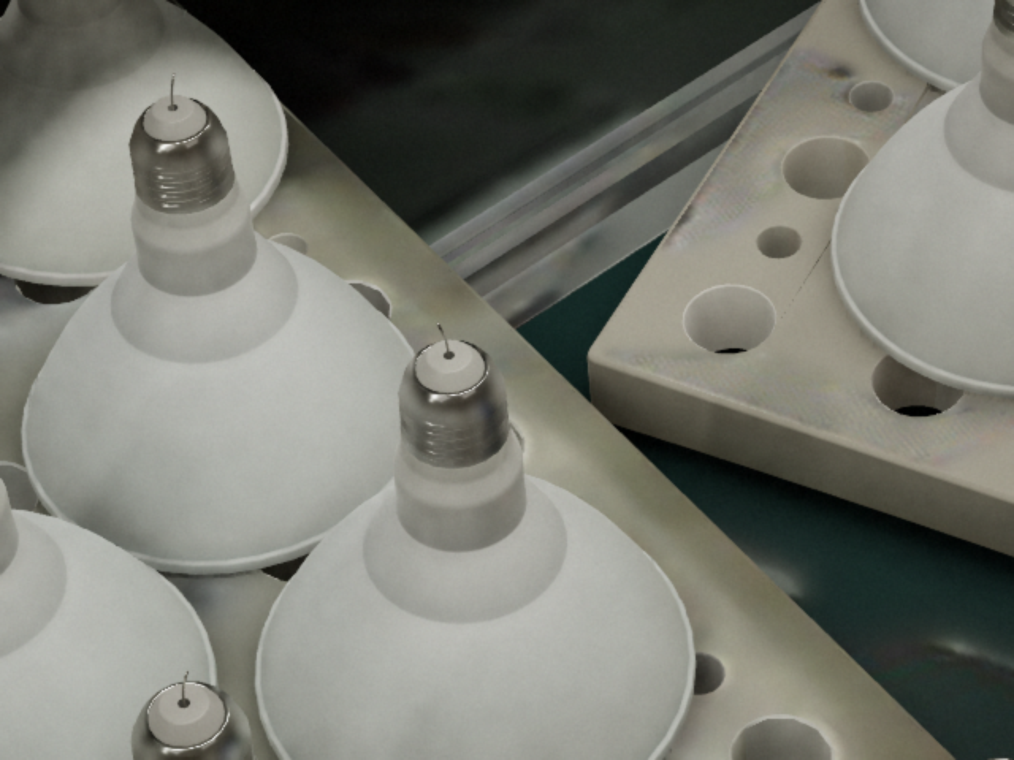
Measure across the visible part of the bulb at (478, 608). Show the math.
True size ~ 10.7 cm
Endpoints: (333, 527), (684, 723)
Size in pixels = sqrt((684 - 333)**2 + (723 - 527)**2) = 402 px
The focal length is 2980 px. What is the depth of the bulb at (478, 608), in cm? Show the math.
Distance from the camera = focal length * true size / size in pixels = 2980 * 10.7 / 402 = 79.3 cm
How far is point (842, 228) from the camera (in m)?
0.91
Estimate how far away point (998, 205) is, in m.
0.85
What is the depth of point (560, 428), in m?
0.87
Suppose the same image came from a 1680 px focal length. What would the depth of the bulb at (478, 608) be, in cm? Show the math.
Distance from the camera = focal length * true size / size in pixels = 1680 * 10.7 / 402 = 44.7 cm
